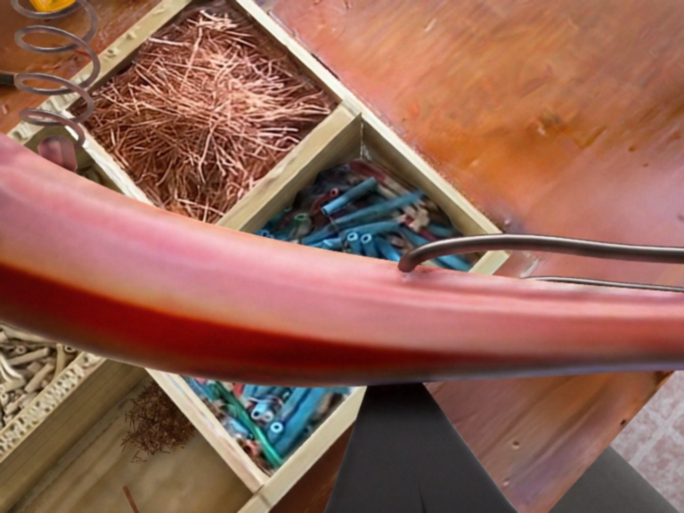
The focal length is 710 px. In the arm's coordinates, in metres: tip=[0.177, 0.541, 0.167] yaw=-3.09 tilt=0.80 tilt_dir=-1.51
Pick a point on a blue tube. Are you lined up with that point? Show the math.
Blue tube: at (369, 182)
Spot straight below the gripper: (366, 413)
Offset right in the image ~ 0.001 m
Offset up in the image ~ 0.071 m
Image right, in the arm's axes = (cos(yaw), sin(yaw)) = (cos(-3.09), sin(-3.09)) = (-0.999, -0.052)
Image up, in the arm's axes = (-sin(yaw), cos(yaw)) = (0.052, -0.999)
Move = offset right * image right + offset up * image up = 0.001 * (-0.999, -0.052) + 0.071 * (0.052, -0.999) = (0.003, -0.071) m
Target = tip + move = (0.177, 0.541) + (0.003, -0.071) = (0.180, 0.470) m
Length of the move = sqrt(0.003**2 + (-0.071)**2) = 0.071 m
Lined up (within 0.02 m)? 0.071 >= 0.02, so no
